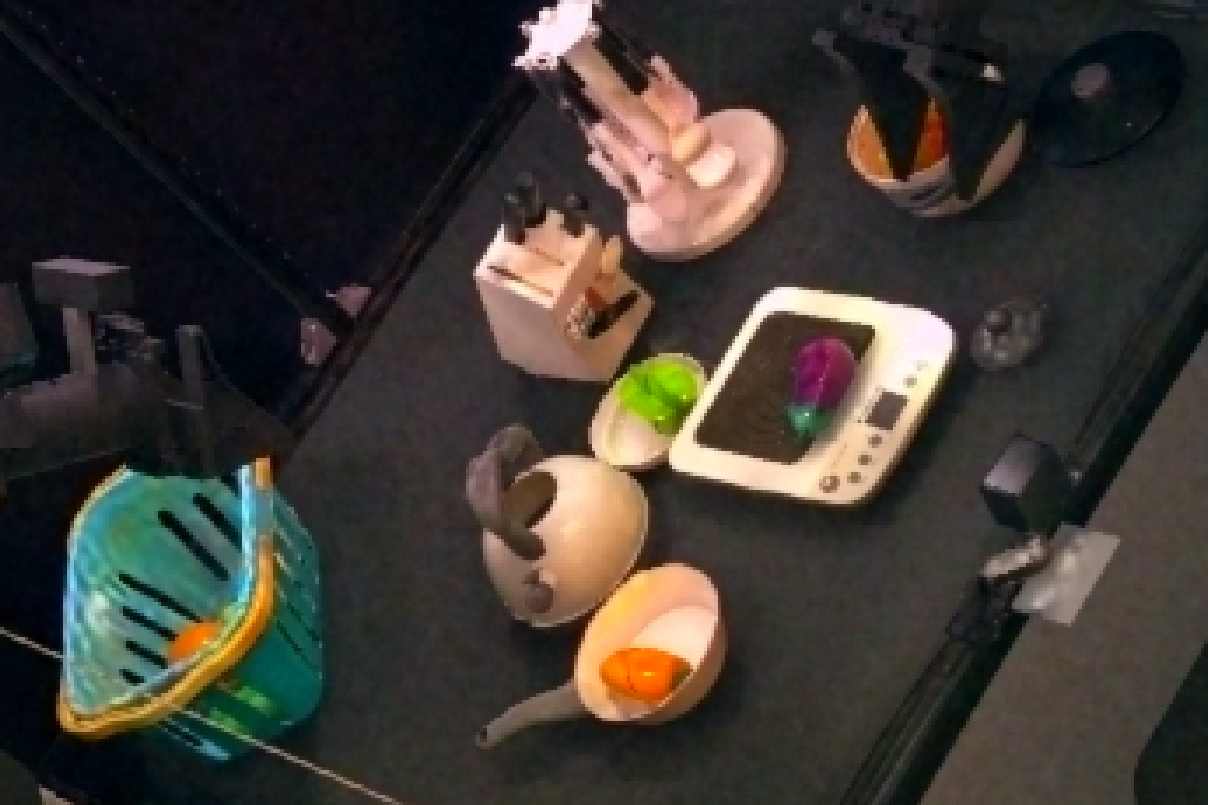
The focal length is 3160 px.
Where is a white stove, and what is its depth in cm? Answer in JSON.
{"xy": [859, 449], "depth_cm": 206.7}
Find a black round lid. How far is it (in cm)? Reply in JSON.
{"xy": [1132, 92], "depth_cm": 213.2}
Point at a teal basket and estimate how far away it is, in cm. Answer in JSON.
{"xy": [99, 624], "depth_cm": 237.7}
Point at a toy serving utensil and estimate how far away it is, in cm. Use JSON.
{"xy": [660, 197], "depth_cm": 234.2}
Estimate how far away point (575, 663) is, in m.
2.17
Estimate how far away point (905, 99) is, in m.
2.04
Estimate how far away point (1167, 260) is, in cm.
203.2
